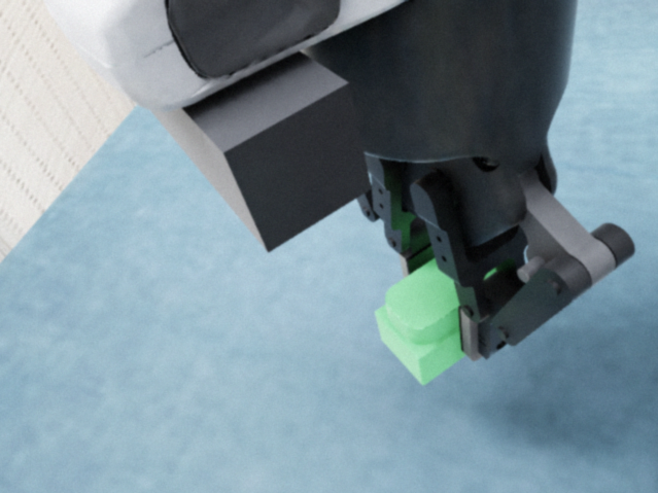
Of the surface at <436, 89> and the surface at <286, 421>, which one is farther from the camera? Answer in a sentence.
=> The surface at <286, 421> is the more distant one.
What's the z-distance of the surface at <332, 9> from the camera? Tell me briefly.
=> About 10 centimeters from the camera.
I'm trying to tell which is farther from the camera, the surface at <268, 318> or the surface at <470, 216>. Answer in a sentence.
=> The surface at <268, 318> is the farther one.
Give me the range from the camera to the surface at <94, 445>. Tell me briefly.
=> Roughly 35 centimeters from the viewpoint.
What's the depth of the surface at <531, 147> in this frame? Answer in a sentence.
=> I'd estimate 15 centimeters.
Estimate the distance that separates the surface at <436, 89> and the surface at <268, 318>. Tell me briefly.
=> approx 28 centimeters
